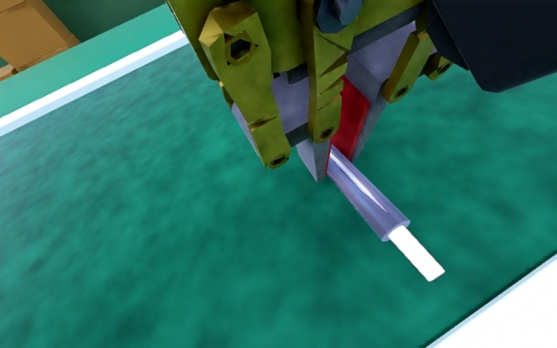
camera to pixel x=175, y=89 distance pls
Tell me briefly. -> Pixel x=175, y=89 is at a depth of 12.6 inches.
camera to the clear tube seen at x=381, y=212 distance pls
Tell me briefly. -> The clear tube seen at x=381, y=212 is at a depth of 4.3 inches.
camera to pixel x=341, y=93 distance pls
Tell me briefly. -> Pixel x=341, y=93 is at a depth of 4.1 inches.
camera to pixel x=354, y=258 distance pls
Tell me briefly. -> Pixel x=354, y=258 is at a depth of 5.3 inches.
camera to pixel x=304, y=17 distance pls
Tell me briefly. -> Pixel x=304, y=17 is at a depth of 1.7 inches.
camera to pixel x=224, y=328 distance pls
Tell me briefly. -> Pixel x=224, y=328 is at a depth of 5.1 inches.
